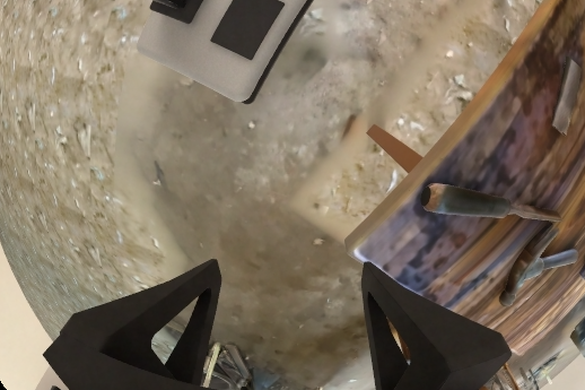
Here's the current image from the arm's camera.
(1) For alignment with the dark handled chisel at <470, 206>, is a left correction of the hand required? True or false?
Solution: false
(2) For alignment with the spot at <525, 144>, is a left correction of the hand required? True or false?
Solution: false
(3) For alignment with the spot at <478, 237>, is a left correction of the hand required? True or false?
Solution: false
(4) For alignment with the spot at <507, 288>, is a left correction of the hand required? True or false?
Solution: false
